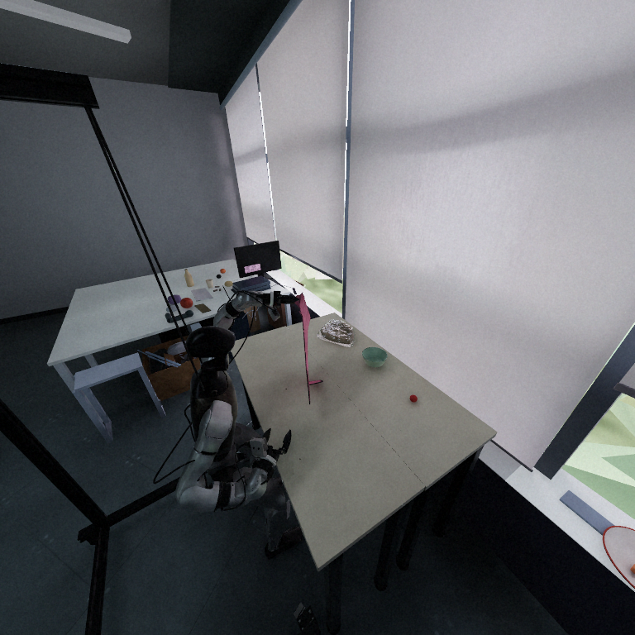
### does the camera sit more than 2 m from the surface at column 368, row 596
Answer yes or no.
no

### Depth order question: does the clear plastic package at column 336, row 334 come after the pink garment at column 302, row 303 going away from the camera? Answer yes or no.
yes

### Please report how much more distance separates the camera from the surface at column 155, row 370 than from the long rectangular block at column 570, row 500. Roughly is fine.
1.1 m

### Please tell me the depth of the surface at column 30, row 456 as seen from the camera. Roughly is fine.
1.0 m

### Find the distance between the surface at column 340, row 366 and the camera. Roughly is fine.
1.3 m

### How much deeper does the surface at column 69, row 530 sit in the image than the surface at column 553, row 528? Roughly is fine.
0.4 m

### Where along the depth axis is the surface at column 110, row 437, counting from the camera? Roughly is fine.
1.8 m

